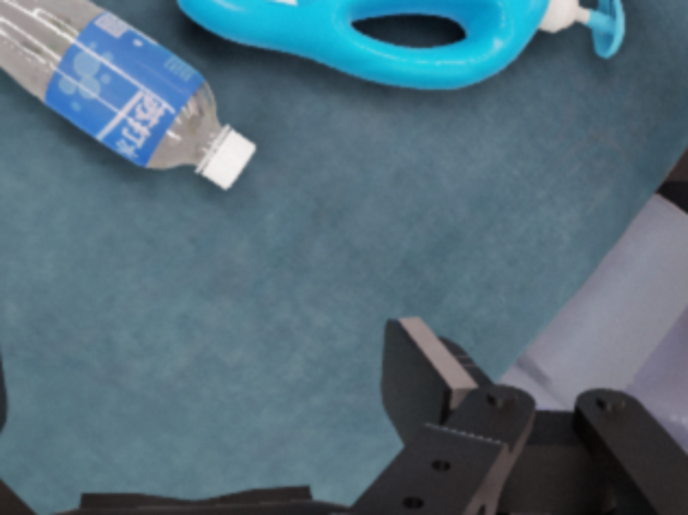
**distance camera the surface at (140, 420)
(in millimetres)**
405 mm

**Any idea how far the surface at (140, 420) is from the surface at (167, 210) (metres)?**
0.132 m

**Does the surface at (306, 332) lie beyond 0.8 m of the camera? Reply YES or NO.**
NO

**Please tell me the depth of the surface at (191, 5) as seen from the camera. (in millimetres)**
351 mm

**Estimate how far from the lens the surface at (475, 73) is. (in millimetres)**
394 mm

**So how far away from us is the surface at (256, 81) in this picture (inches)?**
16.0 in

